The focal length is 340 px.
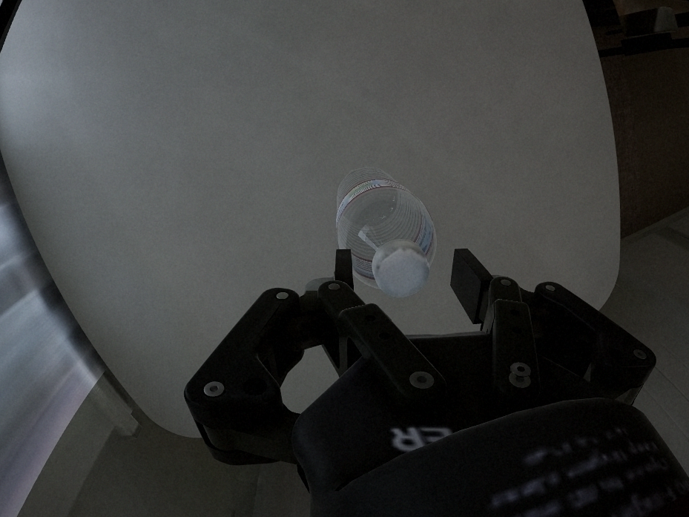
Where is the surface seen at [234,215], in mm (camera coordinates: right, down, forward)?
(-118, -46, 348)

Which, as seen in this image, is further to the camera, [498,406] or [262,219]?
[262,219]

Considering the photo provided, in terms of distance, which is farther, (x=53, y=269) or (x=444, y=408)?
(x=53, y=269)

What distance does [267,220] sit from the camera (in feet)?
1.152

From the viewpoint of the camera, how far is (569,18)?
263mm

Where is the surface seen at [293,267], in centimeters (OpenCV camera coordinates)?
(-5.7, 1.0, 37.2)

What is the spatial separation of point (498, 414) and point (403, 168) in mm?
298

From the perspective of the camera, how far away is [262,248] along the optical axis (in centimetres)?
36.3

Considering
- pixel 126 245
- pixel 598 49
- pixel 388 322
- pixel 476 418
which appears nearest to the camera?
pixel 476 418

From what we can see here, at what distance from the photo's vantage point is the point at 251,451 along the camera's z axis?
0.074 m

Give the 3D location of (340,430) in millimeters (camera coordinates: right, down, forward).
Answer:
(-1, 36, 65)

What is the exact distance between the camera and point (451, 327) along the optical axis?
1.345ft

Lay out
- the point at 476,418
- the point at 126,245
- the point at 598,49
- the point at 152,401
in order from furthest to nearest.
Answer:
the point at 598,49 > the point at 152,401 > the point at 126,245 > the point at 476,418

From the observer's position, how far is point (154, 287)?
0.377m

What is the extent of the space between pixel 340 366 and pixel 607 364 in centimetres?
8.6

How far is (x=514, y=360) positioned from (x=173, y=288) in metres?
0.395

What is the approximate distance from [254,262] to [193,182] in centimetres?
11.2

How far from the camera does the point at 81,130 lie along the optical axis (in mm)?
298

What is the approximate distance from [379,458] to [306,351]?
1.214ft

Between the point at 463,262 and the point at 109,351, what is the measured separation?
0.511 metres

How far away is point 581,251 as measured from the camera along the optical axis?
1.235ft

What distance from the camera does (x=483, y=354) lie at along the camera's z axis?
0.284 feet

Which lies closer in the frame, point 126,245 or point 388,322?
point 388,322
